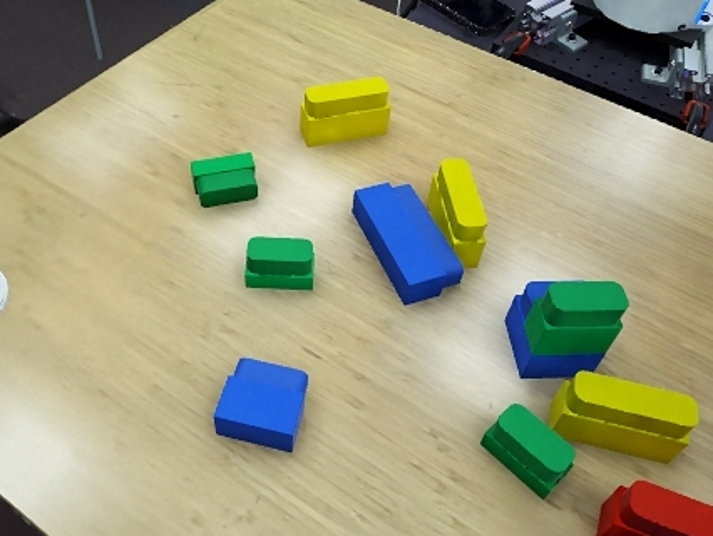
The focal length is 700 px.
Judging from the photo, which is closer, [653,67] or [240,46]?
[240,46]

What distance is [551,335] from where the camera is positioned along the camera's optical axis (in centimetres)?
56.8

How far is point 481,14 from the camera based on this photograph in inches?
41.85

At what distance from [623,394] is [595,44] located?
0.652m

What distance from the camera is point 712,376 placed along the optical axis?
2.093 feet

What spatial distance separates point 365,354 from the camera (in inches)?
24.41

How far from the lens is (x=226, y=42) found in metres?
0.905

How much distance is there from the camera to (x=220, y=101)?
2.717 feet

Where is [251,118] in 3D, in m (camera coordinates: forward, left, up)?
(0.813, 0.122, 0.173)

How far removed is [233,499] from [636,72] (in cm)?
80.3

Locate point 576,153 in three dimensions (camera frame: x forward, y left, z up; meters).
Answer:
(0.818, -0.249, 0.130)

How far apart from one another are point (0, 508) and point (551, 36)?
1.213 meters

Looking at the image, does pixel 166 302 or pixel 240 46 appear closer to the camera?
pixel 166 302

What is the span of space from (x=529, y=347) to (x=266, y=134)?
385mm

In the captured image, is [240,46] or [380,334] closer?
[380,334]

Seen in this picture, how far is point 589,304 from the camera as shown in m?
0.551

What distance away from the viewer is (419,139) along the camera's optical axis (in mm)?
812
